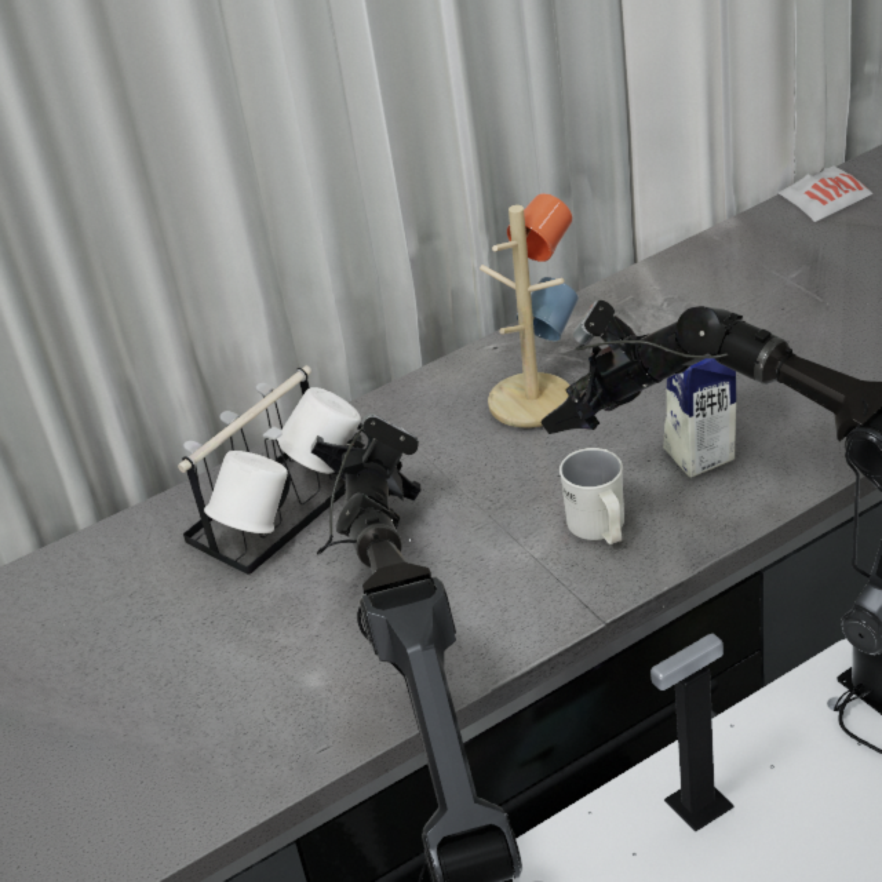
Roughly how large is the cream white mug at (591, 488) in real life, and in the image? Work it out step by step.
Actual size ≈ 12.3 cm
Edge pixels: (590, 448), (593, 540)
Size in the image = √((593 − 590)² + (540 − 448)²) = 92 px
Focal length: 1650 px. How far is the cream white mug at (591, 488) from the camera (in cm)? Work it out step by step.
Distance from the camera = focal length × actual size ÷ size in the image = 1650 × 12.3 ÷ 92 = 220.6 cm
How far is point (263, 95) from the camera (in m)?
2.23
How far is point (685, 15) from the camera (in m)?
2.57
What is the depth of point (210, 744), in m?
2.00
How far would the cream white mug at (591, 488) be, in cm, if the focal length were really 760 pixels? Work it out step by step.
Distance from the camera = focal length × actual size ÷ size in the image = 760 × 12.3 ÷ 92 = 101.6 cm
